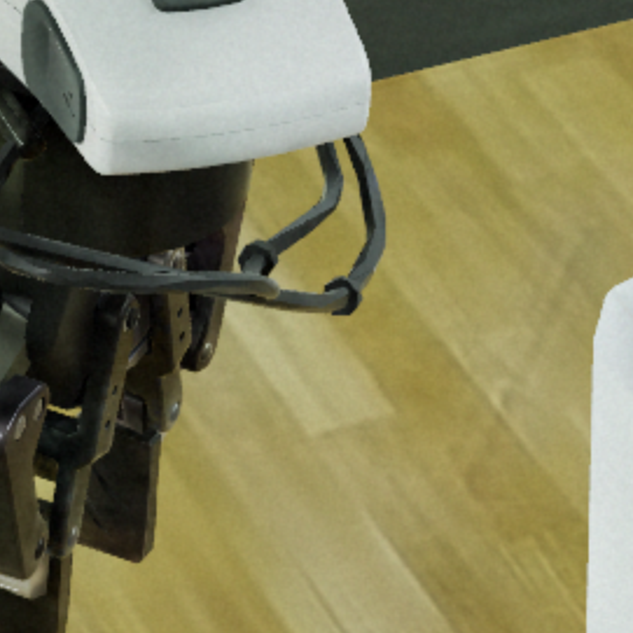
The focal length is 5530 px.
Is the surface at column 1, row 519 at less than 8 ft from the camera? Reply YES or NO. YES
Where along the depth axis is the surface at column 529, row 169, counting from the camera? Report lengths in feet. 5.5 ft or so.
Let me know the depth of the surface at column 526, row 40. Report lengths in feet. Looks like 10.4 ft.
